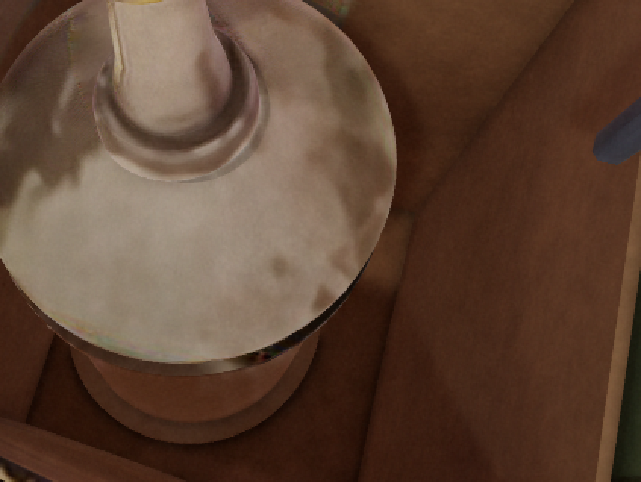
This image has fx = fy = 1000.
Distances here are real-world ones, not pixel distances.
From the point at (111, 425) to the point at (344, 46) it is 0.467 m.
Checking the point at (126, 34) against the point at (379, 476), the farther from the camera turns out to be the point at (379, 476).
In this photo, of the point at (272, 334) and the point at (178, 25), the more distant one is the point at (272, 334).
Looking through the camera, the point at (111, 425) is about 0.840 m away.
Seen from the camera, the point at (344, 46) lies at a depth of 0.492 m.
